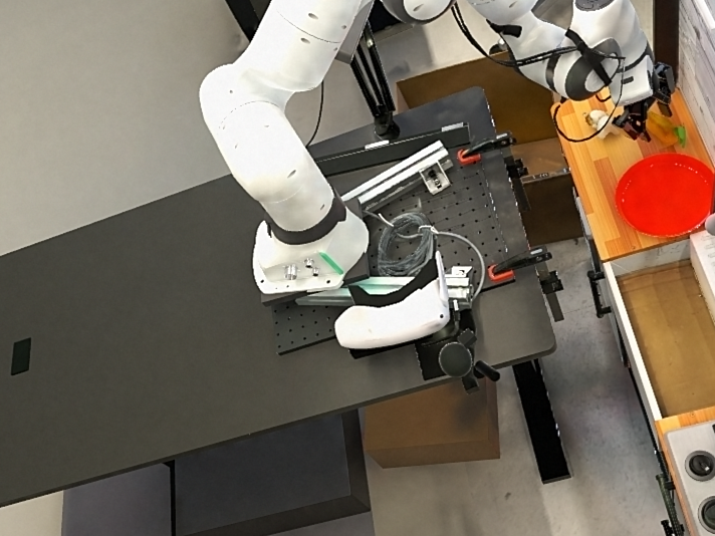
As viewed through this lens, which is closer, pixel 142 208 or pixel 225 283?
pixel 225 283

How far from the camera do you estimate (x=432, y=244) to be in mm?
1521

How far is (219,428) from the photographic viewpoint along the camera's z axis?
1520mm

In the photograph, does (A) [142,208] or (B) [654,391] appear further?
(A) [142,208]

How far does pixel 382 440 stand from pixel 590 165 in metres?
0.798

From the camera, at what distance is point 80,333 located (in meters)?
1.747

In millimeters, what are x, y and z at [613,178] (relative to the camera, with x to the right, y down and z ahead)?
(496, -174, 1645)

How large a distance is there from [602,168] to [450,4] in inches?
26.37

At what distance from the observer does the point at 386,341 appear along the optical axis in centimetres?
133.1

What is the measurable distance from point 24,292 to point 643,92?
1.329 meters

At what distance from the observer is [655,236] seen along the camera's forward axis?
1537 mm

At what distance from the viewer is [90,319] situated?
5.762 ft

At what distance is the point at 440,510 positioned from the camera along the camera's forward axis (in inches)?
79.13

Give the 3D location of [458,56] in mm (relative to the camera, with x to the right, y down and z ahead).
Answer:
(323, -675, 2735)

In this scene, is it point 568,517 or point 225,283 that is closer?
point 225,283

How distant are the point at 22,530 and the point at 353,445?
1.035 m

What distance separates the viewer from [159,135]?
9.958 feet

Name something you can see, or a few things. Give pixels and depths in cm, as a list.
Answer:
- toy carrot (667, 125): 162.0 cm
- red plate (680, 199): 156.8 cm
